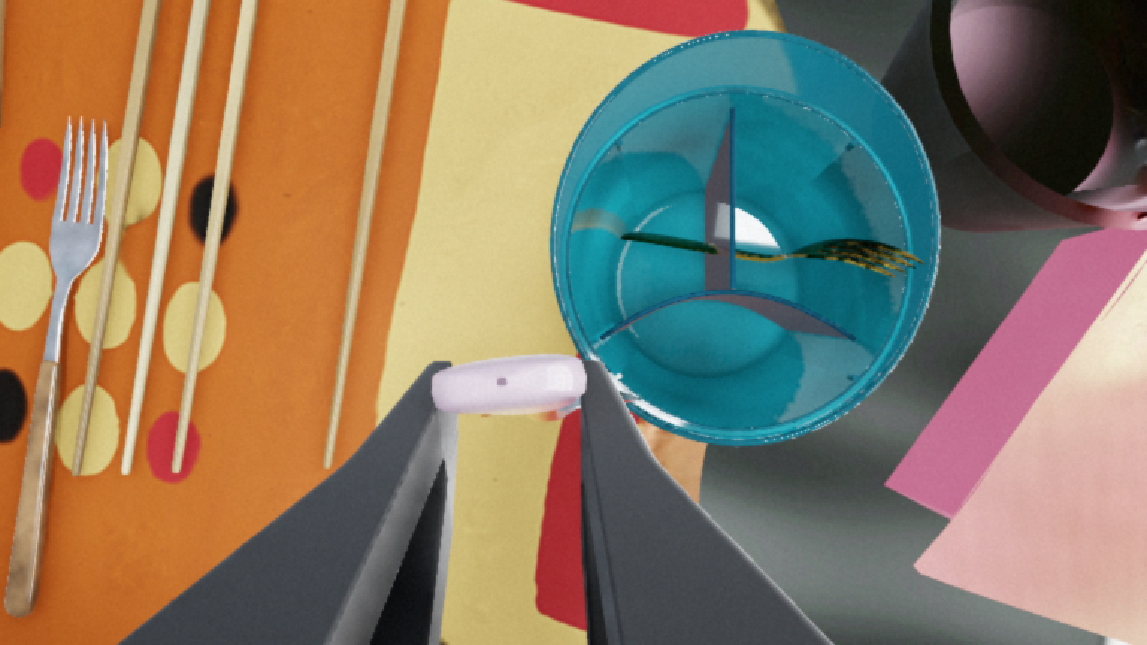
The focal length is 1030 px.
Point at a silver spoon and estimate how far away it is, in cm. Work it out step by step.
Location: (544, 385)
Endpoints: (431, 387), (585, 387)
Span in the image = 585 - 431 = 154 px
Physical span: about 2.0 cm
Depth = focal length * physical span / span in the image = 1030 * 2.0 / 154 = 13.4 cm
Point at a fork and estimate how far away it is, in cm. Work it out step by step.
Location: (67, 254)
Endpoints: (21, 616), (92, 121)
Span in the image = sqrt((92 - 21)^2 + (616 - 121)^2) = 500 px
Physical span: about 22.0 cm
Depth = focal length * physical span / span in the image = 1030 * 22.0 / 500 = 45.3 cm
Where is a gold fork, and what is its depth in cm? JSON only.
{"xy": [856, 245], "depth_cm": 34.1}
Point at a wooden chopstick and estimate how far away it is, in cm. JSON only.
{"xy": [103, 294], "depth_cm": 45.4}
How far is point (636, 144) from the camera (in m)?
0.361
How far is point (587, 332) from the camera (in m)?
0.348
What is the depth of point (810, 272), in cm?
42.9
